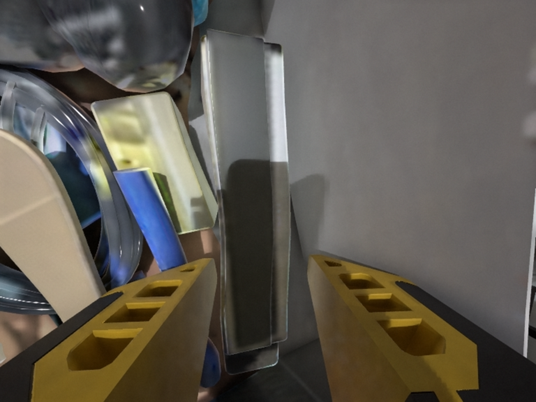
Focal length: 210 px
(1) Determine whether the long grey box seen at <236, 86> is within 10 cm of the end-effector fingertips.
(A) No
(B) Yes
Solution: (B) Yes
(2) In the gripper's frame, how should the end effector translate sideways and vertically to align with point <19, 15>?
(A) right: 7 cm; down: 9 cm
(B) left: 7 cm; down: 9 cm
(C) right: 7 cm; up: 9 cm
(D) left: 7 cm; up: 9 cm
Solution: (D) left: 7 cm; up: 9 cm
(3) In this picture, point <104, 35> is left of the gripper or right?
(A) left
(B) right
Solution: (A) left
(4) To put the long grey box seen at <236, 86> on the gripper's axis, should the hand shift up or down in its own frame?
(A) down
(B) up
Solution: (B) up
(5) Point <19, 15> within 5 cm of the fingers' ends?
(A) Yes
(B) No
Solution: (B) No
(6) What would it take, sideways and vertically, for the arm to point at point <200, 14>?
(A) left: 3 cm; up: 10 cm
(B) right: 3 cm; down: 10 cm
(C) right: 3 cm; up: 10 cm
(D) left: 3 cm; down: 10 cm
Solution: (A) left: 3 cm; up: 10 cm
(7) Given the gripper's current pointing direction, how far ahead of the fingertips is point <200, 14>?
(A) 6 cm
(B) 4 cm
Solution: (A) 6 cm
